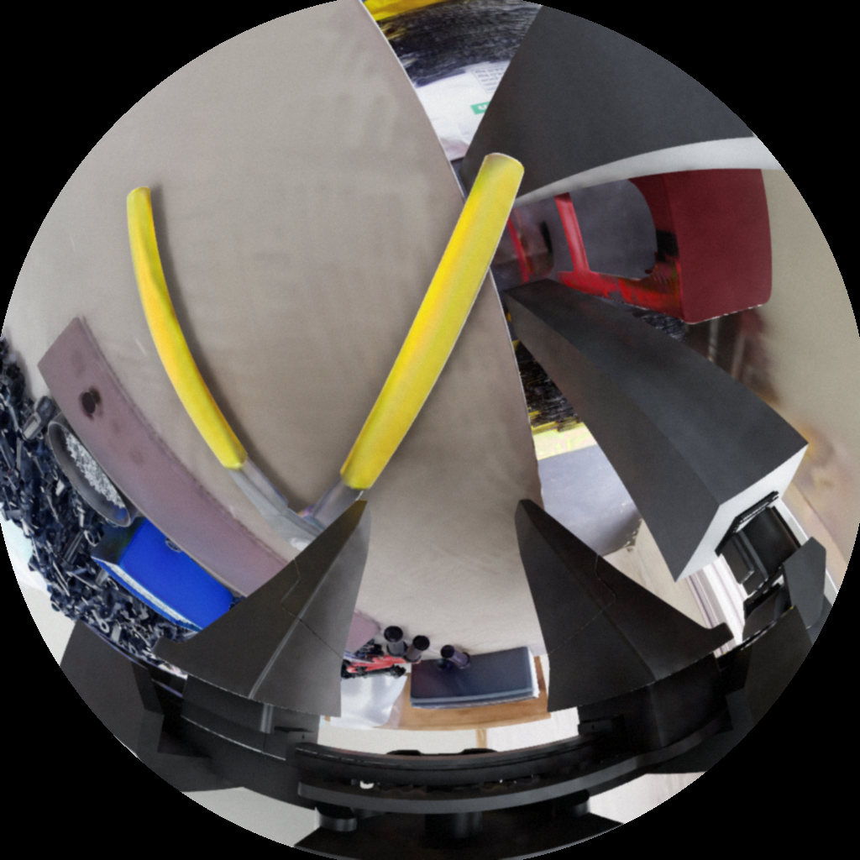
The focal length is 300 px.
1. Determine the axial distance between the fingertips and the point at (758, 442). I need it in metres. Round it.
Approximately 0.05 m
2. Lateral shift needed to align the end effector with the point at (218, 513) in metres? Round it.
Left: 0.11 m
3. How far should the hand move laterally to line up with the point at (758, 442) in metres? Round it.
Right: 0.28 m
